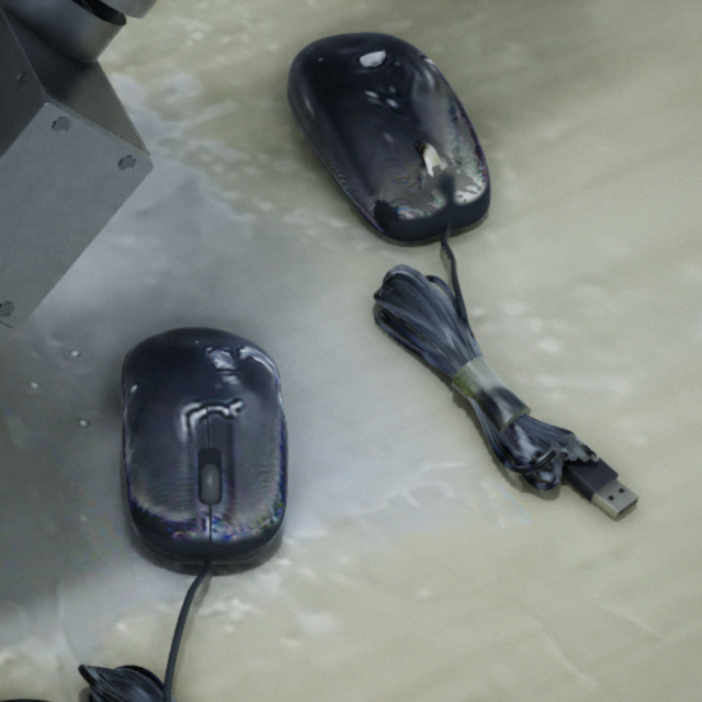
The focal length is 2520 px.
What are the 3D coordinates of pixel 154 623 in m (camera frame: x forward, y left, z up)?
(0.886, 0.069, -0.096)

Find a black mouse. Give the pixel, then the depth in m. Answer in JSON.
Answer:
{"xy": [364, 140], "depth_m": 1.020}

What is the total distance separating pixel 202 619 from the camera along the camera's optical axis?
89.0cm

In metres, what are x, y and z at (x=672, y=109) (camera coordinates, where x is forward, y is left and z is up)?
(1.099, -0.140, 0.105)

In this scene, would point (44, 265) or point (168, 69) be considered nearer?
point (44, 265)

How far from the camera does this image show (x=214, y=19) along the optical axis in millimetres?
1106

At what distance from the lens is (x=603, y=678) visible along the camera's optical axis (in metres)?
0.89

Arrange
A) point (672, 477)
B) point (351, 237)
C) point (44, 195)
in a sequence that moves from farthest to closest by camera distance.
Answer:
point (351, 237), point (672, 477), point (44, 195)

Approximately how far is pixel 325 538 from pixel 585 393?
130mm

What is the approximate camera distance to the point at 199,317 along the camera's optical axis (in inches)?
38.80

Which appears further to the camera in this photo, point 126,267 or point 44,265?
point 126,267

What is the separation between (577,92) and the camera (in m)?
1.10

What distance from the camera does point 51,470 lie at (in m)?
0.93

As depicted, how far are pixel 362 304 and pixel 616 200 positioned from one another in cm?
12.9

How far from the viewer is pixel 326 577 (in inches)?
35.77

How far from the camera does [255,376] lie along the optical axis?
0.93 meters

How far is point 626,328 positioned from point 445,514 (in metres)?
0.13

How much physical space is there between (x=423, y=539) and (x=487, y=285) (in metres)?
0.13
